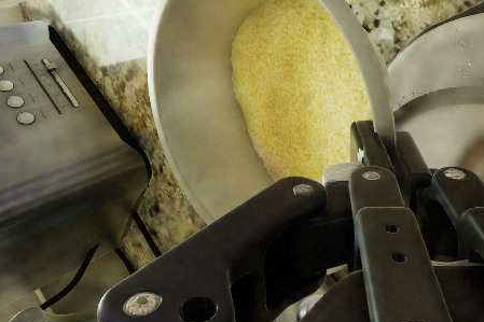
### Where is the silver toaster at (18, 156) left-right relative to the gripper fingers, and how far?
About 0.283 m left.

### In the wrist cam view, is the silver toaster at (18, 156) up or down from where the gripper points, and by how much?
Looks like 0.135 m down.

### What is the depth value of the silver toaster at (18, 156)?
It's 0.472 m away.

